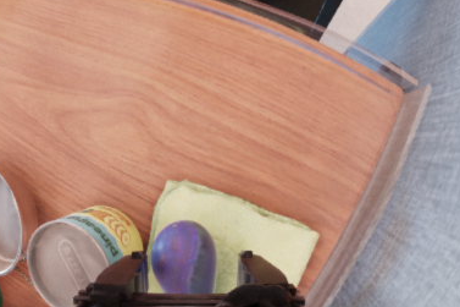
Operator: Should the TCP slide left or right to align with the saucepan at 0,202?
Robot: left
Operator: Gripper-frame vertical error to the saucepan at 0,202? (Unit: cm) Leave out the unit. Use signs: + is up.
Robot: 2.9
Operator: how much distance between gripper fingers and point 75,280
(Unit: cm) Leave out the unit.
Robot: 7.8
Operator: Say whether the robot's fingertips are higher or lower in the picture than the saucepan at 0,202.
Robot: lower
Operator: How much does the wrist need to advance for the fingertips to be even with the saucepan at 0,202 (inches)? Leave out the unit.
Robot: 2.9
